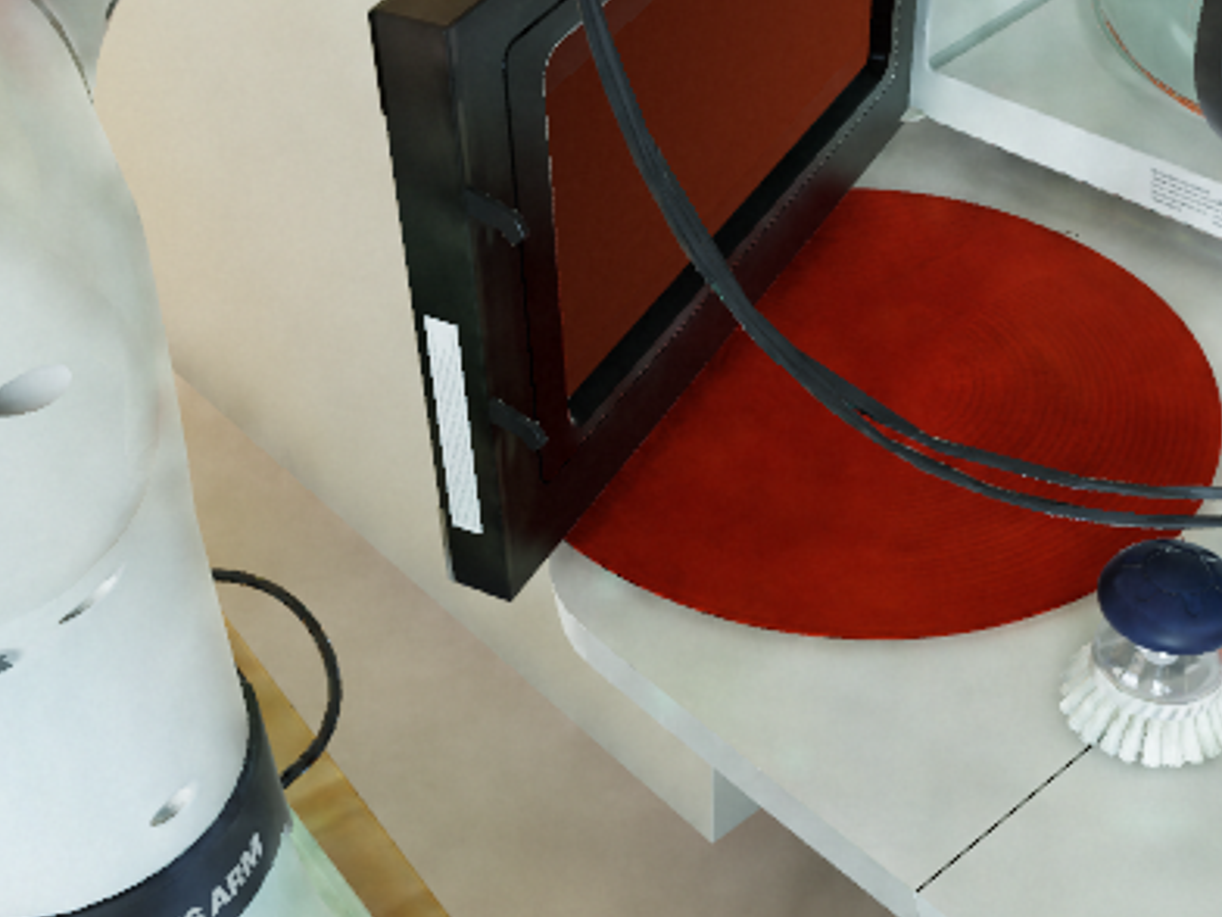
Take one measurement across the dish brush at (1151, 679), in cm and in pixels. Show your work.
Physical span ≈ 9.3 cm
Edges: (1145, 763), (1163, 539)
Apparent span = √((1163 - 1145)² + (763 - 539)²) = 225 px
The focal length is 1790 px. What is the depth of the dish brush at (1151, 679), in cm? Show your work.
Depth = focal length · physical span / apparent span = 1790 · 9.3 / 225 = 74.0 cm
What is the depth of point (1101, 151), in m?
1.00
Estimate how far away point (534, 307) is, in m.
0.73
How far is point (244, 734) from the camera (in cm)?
50.2
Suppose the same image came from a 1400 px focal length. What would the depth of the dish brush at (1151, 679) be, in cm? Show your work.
Depth = focal length · physical span / apparent span = 1400 · 9.3 / 225 = 57.9 cm
